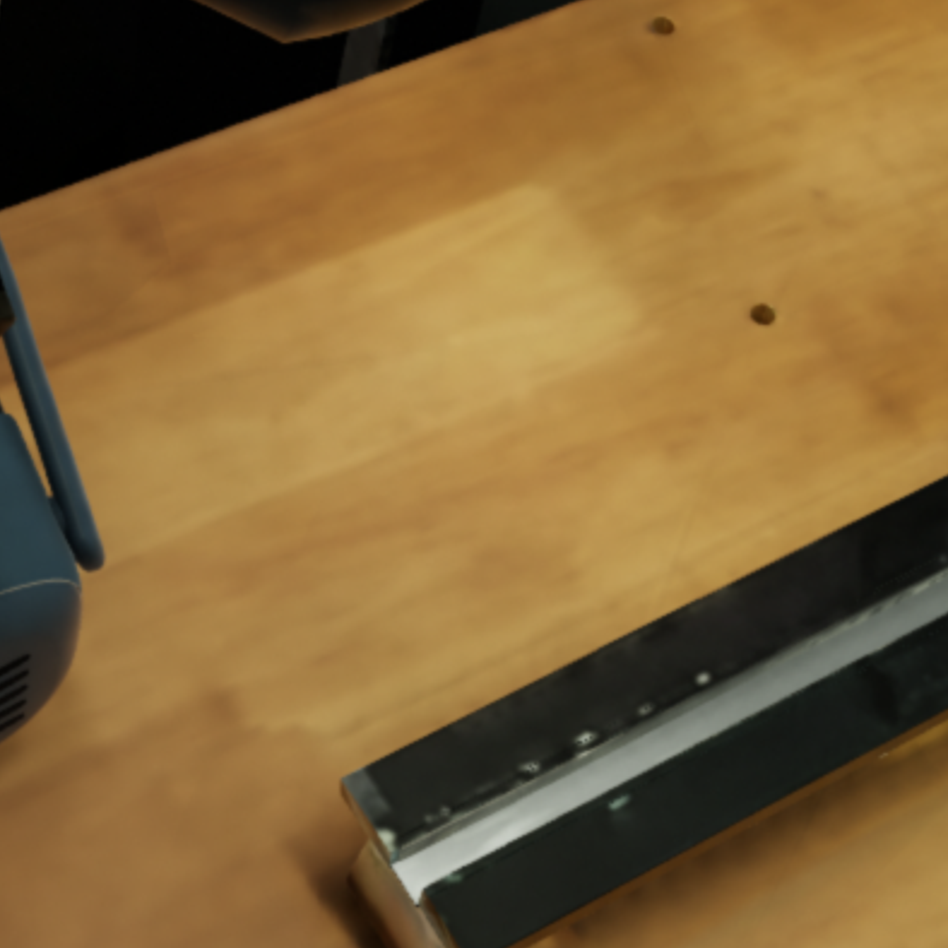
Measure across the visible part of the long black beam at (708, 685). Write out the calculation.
True size ≈ 6.9 cm
Opposite edges: (671, 613), (773, 812)
Size in pixels = sqrt((773 - 671)^2 + (812 - 613)^2) = 224 px
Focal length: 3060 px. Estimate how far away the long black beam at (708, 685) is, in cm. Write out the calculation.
Distance from the camera = focal length * true size / size in pixels = 3060 * 6.9 / 224 = 94.3 cm
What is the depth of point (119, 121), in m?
1.772
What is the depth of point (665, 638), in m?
0.927
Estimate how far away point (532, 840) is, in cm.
88.4
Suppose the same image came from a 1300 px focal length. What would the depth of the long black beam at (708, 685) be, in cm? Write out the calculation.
Distance from the camera = focal length * true size / size in pixels = 1300 * 6.9 / 224 = 40.0 cm
